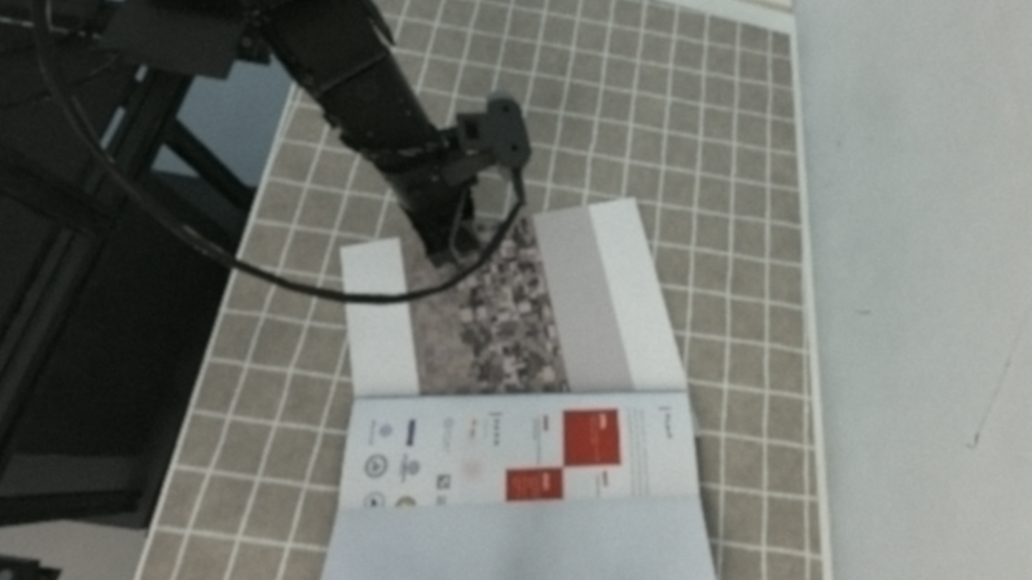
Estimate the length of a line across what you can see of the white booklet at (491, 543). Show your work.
Physical size ≈ 29.1 cm
Endpoints: (325, 557), (704, 526)
Size in pixels = √((704 - 325)² + (557 - 526)²) = 380 px
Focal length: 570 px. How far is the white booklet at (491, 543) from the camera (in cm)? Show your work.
Depth = focal length × physical size / size in pixels = 570 × 29.1 / 380 = 43.6 cm
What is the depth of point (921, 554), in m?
0.382
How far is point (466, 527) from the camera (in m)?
0.444
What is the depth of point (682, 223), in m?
0.588
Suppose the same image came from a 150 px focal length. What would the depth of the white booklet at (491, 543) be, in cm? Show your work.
Depth = focal length × physical size / size in pixels = 150 × 29.1 / 380 = 11.5 cm
